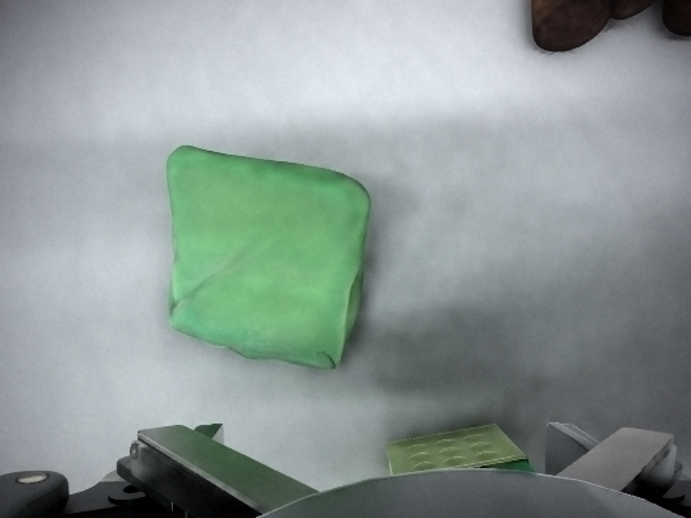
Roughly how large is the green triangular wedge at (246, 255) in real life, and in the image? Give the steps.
Physical span ≈ 7.9 cm
Edges: (173, 244), (363, 275)
Apparent span = √((363 − 173)² + (275 − 244)²) = 193 px
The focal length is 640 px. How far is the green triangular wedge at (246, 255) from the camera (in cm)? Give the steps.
Depth = focal length × physical span / apparent span = 640 × 7.9 / 193 = 26.2 cm
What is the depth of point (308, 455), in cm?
30.8
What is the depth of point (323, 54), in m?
0.293
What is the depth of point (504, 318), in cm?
30.2
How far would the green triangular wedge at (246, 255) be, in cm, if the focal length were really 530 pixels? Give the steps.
Depth = focal length × physical span / apparent span = 530 × 7.9 / 193 = 21.7 cm
